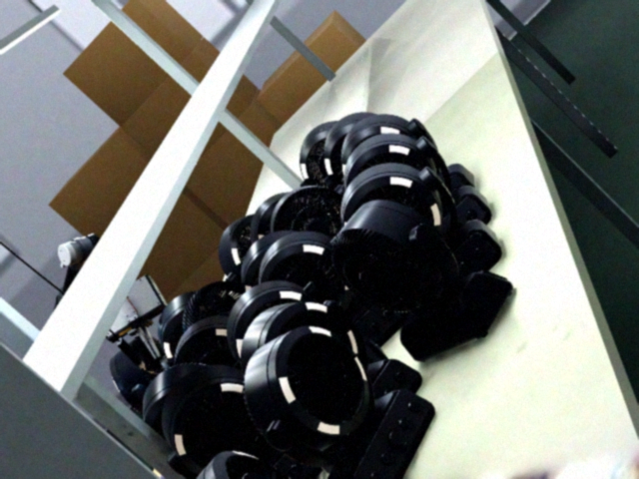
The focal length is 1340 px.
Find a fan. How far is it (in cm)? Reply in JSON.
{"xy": [354, 256], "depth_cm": 212.4}
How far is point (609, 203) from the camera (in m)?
3.437
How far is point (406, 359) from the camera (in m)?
2.333
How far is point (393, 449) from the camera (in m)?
1.969
